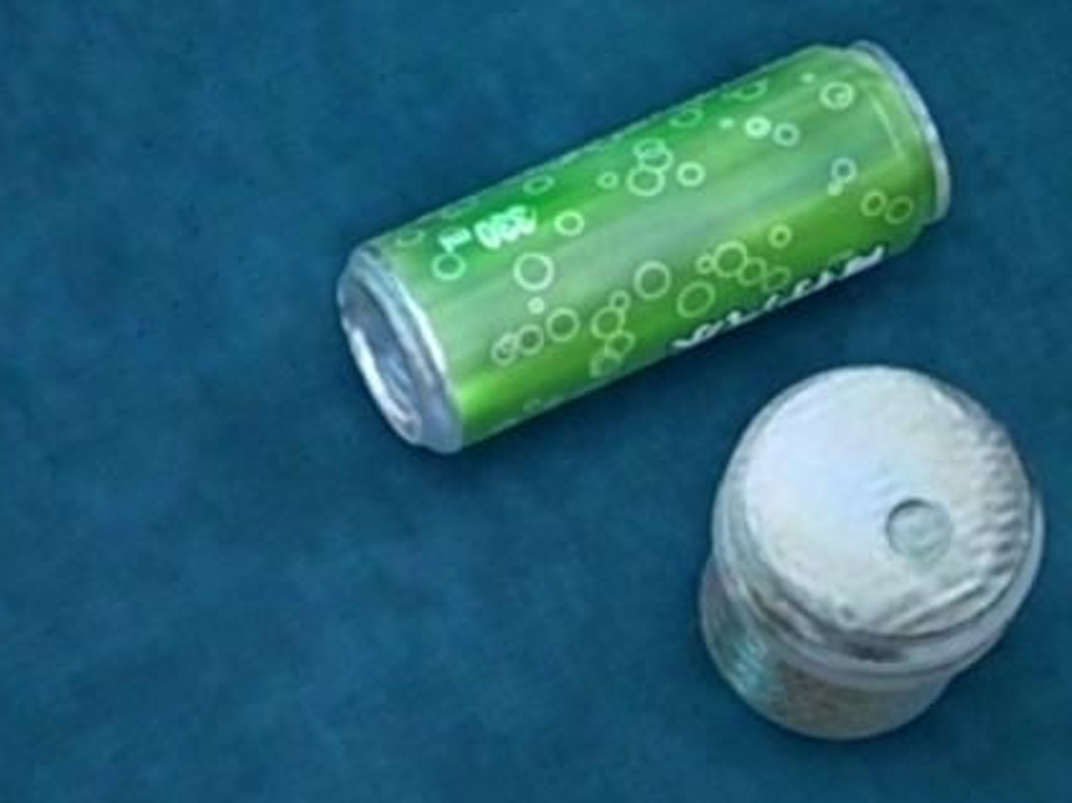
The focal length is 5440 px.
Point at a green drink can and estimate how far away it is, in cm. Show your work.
Position in the image: (783, 217)
Edge pixels: (360, 368), (929, 116)
Apparent size = √((929 − 360)² + (368 − 116)²) = 622 px
Real size ≈ 15.4 cm
Distance from the camera = focal length × real size / apparent size = 5440 × 15.4 / 622 = 134.7 cm
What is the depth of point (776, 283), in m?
1.346
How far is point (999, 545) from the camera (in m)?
1.270
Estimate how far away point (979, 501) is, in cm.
127.5
